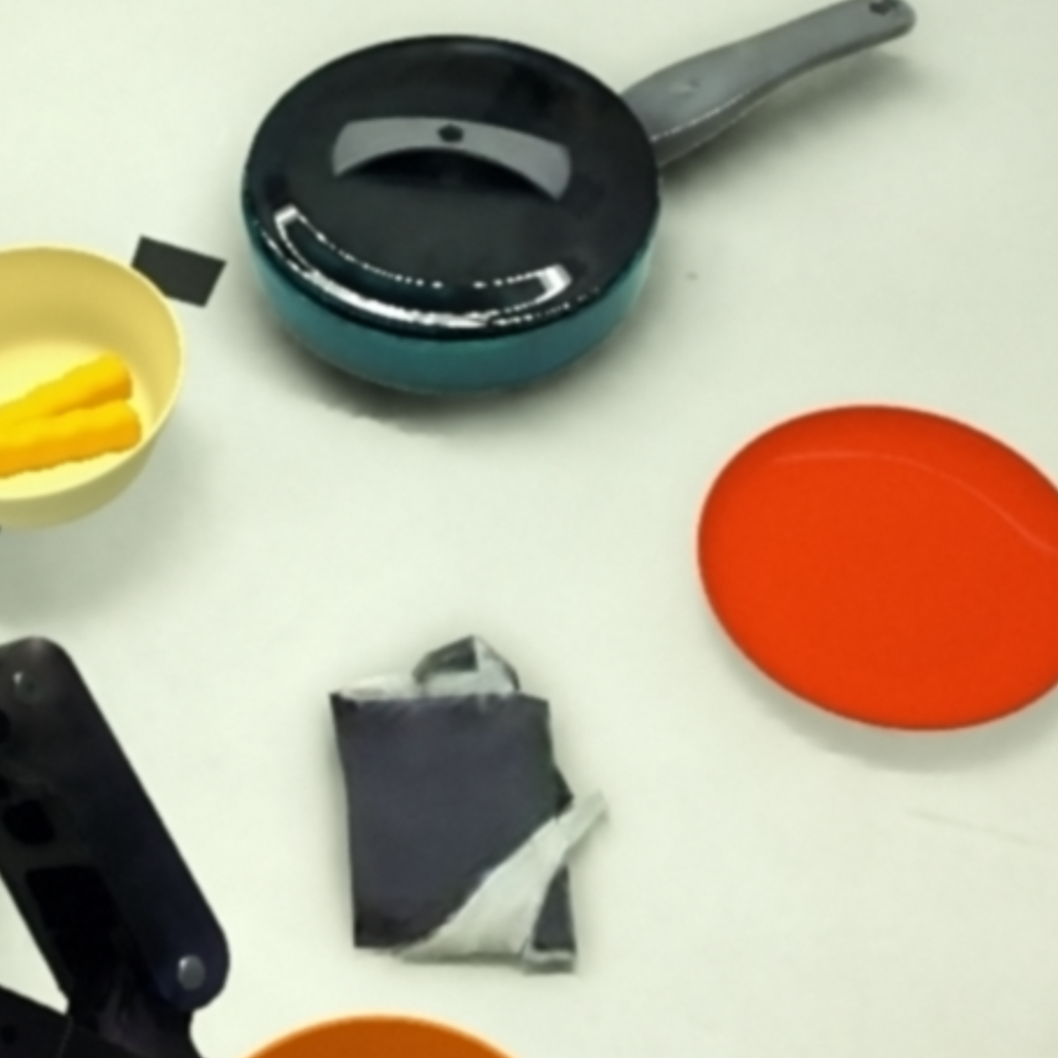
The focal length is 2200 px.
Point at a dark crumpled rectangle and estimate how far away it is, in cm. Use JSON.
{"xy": [489, 838], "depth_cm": 50.4}
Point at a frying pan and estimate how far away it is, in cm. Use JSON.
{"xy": [408, 233], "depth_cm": 57.9}
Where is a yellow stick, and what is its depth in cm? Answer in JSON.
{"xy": [17, 445], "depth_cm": 55.5}
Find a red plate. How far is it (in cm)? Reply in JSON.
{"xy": [866, 531], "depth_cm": 55.3}
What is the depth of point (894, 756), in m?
0.520
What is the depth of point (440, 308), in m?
0.568
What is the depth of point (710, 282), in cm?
61.2
